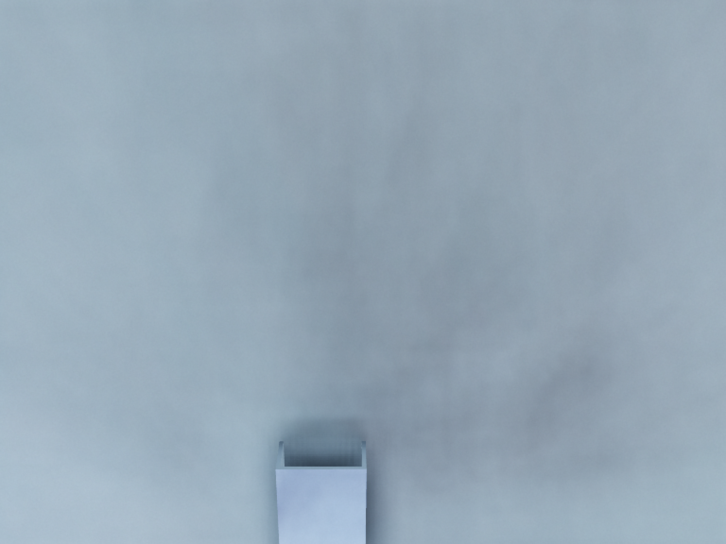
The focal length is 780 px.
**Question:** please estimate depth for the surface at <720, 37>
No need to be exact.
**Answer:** Around 9 cm.

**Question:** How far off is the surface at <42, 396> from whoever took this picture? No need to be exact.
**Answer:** Around 11 cm.

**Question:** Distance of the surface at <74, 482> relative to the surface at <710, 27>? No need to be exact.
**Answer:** Around 11 cm.

